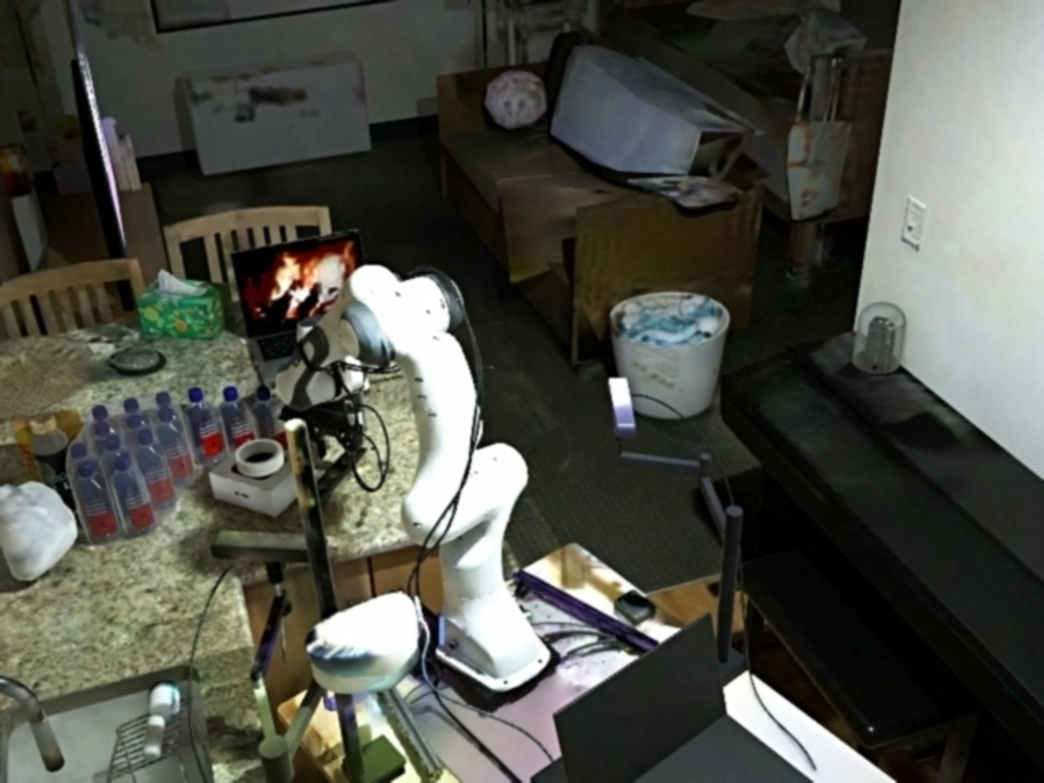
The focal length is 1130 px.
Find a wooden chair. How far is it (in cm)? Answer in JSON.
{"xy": [112, 273], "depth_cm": 296.0}
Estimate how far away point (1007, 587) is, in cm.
224.4
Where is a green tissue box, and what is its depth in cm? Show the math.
Pixel: (192, 318)
Edges: (136, 300), (232, 309)
Size in the image = sqrt((232 - 136)^2 + (309 - 300)^2) = 96 px
Real size: about 22.7 cm
Depth = focal length * real size / size in the image = 1130 * 22.7 / 96 = 267.2 cm
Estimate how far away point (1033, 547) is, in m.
2.301
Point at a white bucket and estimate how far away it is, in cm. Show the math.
Pixel: (651, 331)
Edges: (612, 340), (720, 361)
Size in the image = sqrt((720 - 612)^2 + (361 - 340)^2) = 110 px
Real size: about 39.6 cm
Depth = focal length * real size / size in the image = 1130 * 39.6 / 110 = 406.8 cm
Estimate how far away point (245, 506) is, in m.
2.391
